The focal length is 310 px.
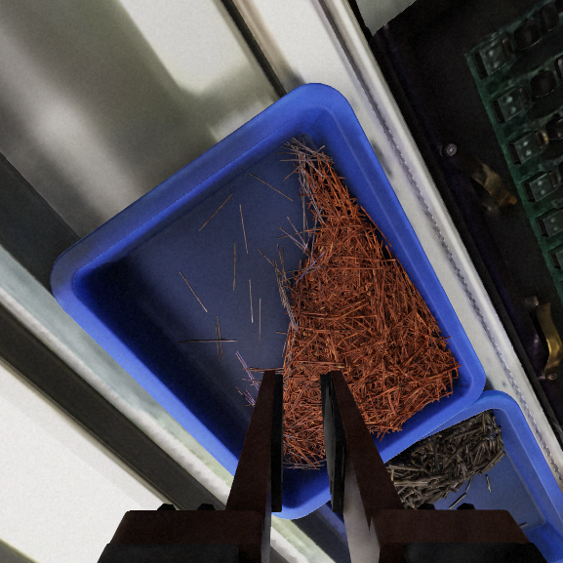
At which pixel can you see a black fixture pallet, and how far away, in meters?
(540, 320), 0.229 meters

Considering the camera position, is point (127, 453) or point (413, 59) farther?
point (127, 453)

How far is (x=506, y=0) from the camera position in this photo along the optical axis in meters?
0.171

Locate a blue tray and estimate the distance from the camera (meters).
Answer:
(131, 269), 0.193 meters

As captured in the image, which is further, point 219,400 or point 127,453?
point 127,453

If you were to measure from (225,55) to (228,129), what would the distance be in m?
0.038

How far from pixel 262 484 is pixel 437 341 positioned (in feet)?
0.557

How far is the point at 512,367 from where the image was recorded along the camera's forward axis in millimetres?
252

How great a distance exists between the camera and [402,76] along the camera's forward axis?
17.4cm

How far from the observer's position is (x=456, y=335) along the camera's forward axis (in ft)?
0.669

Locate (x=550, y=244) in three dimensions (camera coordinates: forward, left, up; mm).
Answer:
(218, -192, 27)

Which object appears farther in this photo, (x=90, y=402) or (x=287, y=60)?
(x=90, y=402)

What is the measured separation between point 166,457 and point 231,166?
43.6 centimetres

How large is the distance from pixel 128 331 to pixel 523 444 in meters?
0.296

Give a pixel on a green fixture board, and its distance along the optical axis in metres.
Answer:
[512,98], 0.179 metres

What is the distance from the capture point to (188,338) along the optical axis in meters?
0.209

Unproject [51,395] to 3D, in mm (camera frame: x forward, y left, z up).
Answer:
(355, 260, -129)

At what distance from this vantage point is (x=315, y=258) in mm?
202

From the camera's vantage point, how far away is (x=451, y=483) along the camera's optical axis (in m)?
0.243

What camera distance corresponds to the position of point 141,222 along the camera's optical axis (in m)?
0.159
